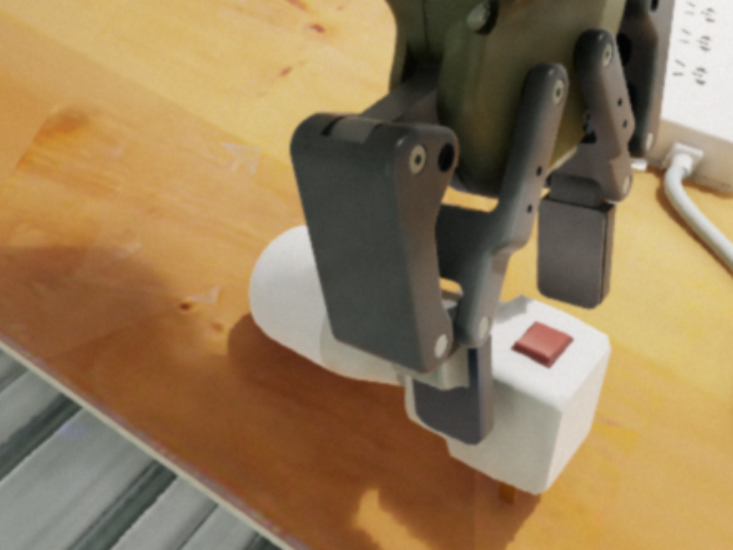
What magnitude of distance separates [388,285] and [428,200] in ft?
0.065

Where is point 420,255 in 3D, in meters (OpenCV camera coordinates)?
(0.011, -0.004, 0.162)

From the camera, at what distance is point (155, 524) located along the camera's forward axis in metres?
0.250

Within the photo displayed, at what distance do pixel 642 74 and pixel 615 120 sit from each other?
0.038m

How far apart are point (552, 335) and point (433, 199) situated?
0.099 metres

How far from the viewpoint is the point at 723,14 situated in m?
0.528

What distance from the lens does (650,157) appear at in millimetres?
443

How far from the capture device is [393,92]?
169 mm

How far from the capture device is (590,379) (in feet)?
0.790

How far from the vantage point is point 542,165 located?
187 mm

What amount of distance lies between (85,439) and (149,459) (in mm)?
24

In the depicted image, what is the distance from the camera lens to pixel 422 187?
6.12 inches

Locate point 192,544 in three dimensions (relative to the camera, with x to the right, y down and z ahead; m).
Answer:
(-0.057, 0.088, 0.249)

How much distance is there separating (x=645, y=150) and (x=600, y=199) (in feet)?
0.070

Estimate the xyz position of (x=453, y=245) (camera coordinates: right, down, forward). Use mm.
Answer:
(21, -7, 192)

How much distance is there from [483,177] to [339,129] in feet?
0.151

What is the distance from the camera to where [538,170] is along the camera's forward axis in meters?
0.187

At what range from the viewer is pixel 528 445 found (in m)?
0.240
